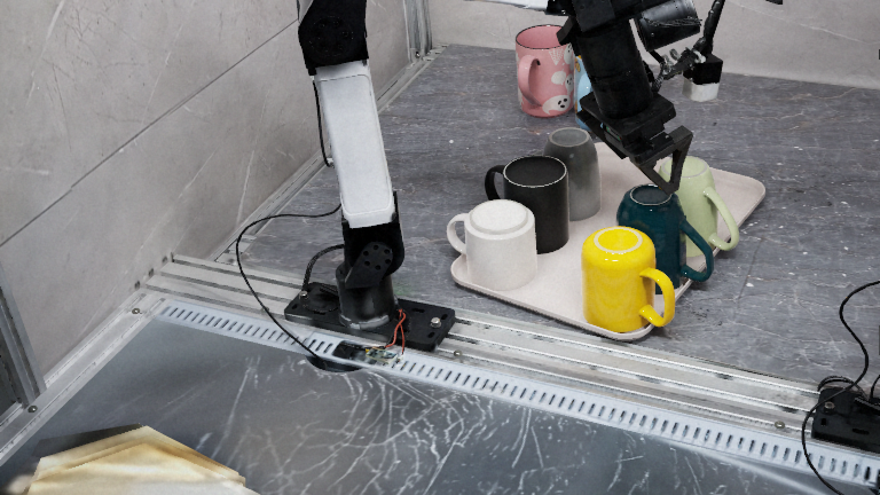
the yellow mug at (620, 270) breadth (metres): 0.10
